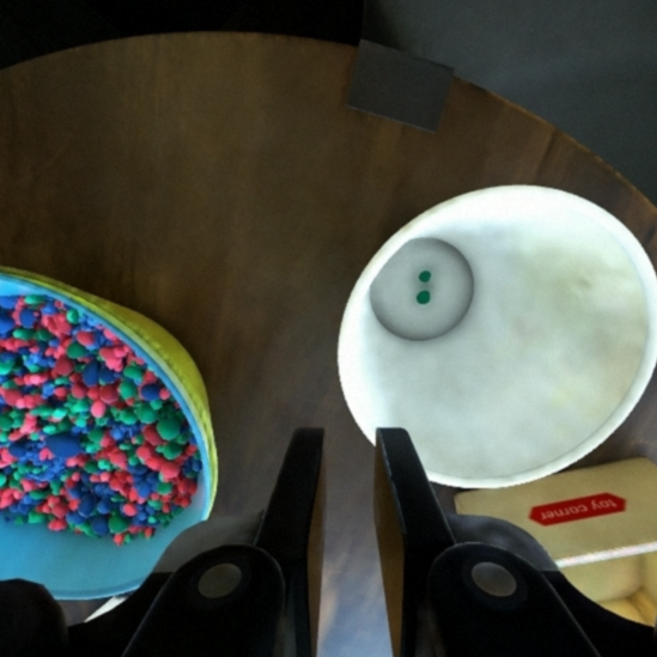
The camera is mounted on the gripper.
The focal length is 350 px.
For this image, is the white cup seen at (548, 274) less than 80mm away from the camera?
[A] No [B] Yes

A

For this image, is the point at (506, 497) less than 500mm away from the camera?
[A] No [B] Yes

B

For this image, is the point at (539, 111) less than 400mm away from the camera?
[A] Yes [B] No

B

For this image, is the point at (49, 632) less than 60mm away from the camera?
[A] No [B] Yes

B

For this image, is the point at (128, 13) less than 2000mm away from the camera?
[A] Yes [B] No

A

